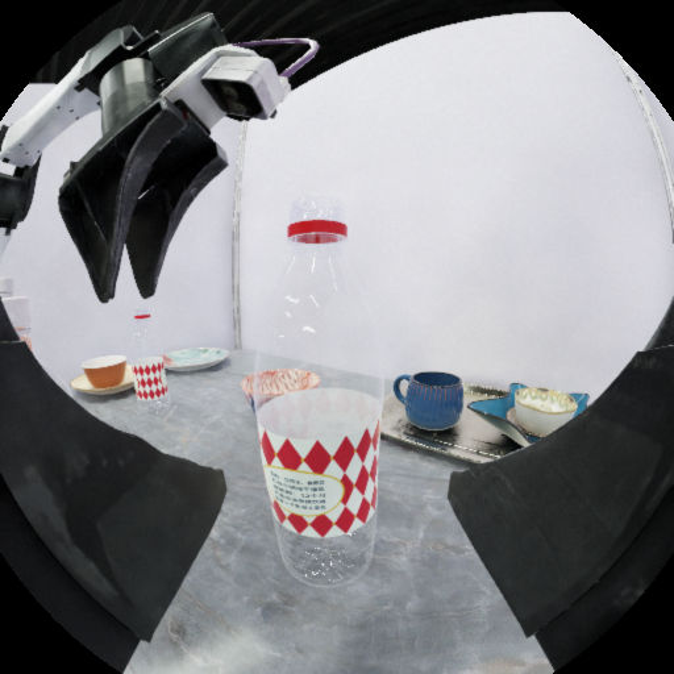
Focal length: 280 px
How far apart are the fingertips and the clear bottle near 324,392? Give it in cm. Round it. Number only.
Answer: 3
Work out how the tool tip must move in its own frame to touch pixel 213,163. Give it in cm. Round it. Number only. Count right and up and forward as positive.
Answer: [-9, 16, 10]
What do the fingertips have to move, sideways, up/down and forward/back, to reach pixel 342,591? Give it in cm. Round it. Number only. Use signs: + is right and up and forward.
Answer: [0, -12, 2]
What lateral offset do the fingertips have to make up to be aligned with the dark blue mug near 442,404? Give it in cm. Round it. Number only. Use signs: + is right.
Answer: 13
Operator check: the blue star-shaped dish near 491,408 left or right of TCP?
Answer: right
left or right to line up w/ pixel 158,432?
Answer: left
